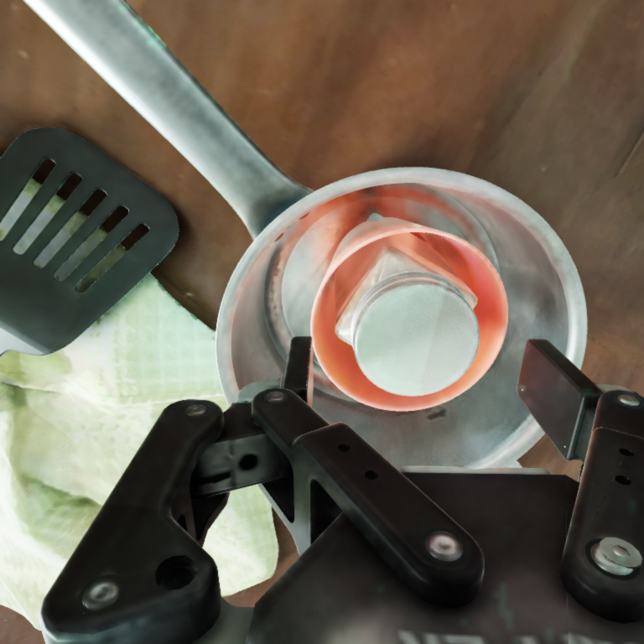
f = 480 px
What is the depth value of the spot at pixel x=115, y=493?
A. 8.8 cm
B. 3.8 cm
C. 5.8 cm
A
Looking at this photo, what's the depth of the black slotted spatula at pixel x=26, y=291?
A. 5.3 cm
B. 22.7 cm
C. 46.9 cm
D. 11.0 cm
B
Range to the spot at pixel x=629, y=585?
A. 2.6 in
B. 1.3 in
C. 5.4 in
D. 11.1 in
A
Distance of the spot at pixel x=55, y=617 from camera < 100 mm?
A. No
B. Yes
B
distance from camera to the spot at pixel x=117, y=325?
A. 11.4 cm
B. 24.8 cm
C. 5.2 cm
B
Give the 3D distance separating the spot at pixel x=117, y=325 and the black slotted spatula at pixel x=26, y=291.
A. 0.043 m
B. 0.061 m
A
